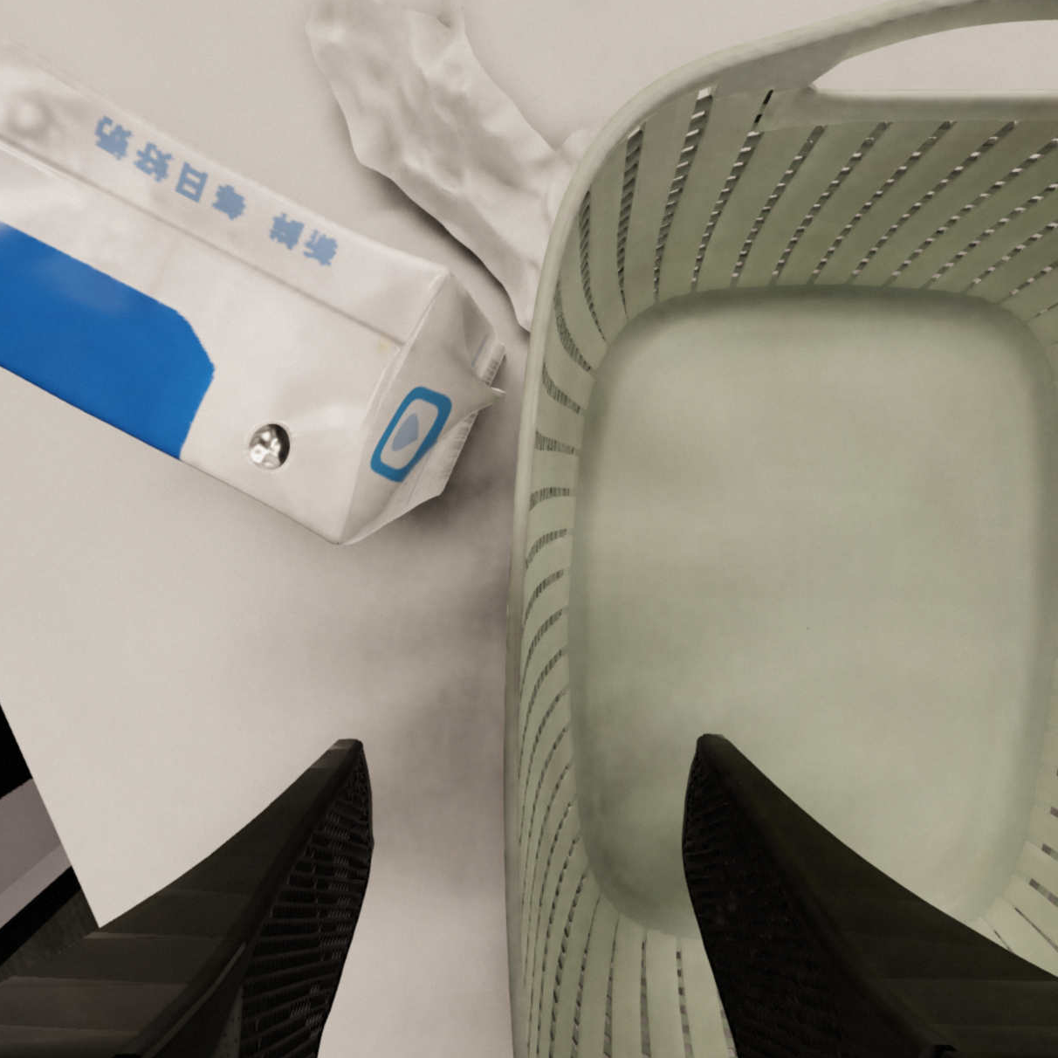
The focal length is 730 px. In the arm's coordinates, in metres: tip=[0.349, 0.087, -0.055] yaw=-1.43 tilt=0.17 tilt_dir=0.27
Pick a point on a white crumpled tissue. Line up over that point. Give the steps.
White crumpled tissue: pixel (470, 149)
Going straight down, the gripper lands at: (533, 699)
Gap right in the picture ≈ -0.015 m
Gap up in the picture ≈ 0.123 m
Picture right, in the arm's axes = (cos(yaw), sin(yaw)) = (cos(-1.43), sin(-1.43)) = (0.140, -0.990)
Picture up, in the arm's axes = (-sin(yaw), cos(yaw)) = (0.990, 0.140)
Move = gap right × picture right + gap up × picture up = -0.015 × (0.140, -0.990) + 0.123 × (0.990, 0.140) = (0.120, 0.032) m
Target = tip + move = (0.349, 0.087) + (0.120, 0.032) = (0.469, 0.119) m
Length of the move = √(0.120² + 0.032²) = 0.124 m
Lined up to begin with (within 0.02 m)? 0.124 ≥ 0.02, so no
